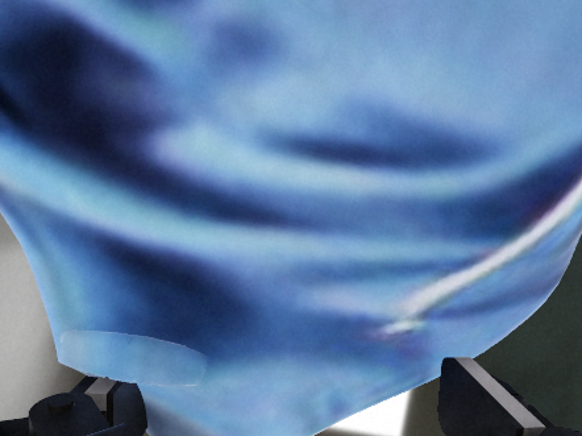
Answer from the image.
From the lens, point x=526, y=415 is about 103 mm away.
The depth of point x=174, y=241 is 108 mm.
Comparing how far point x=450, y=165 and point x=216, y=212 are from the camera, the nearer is point x=450, y=165.
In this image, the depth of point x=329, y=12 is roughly 75 mm.
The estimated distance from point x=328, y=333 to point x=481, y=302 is 41 mm.
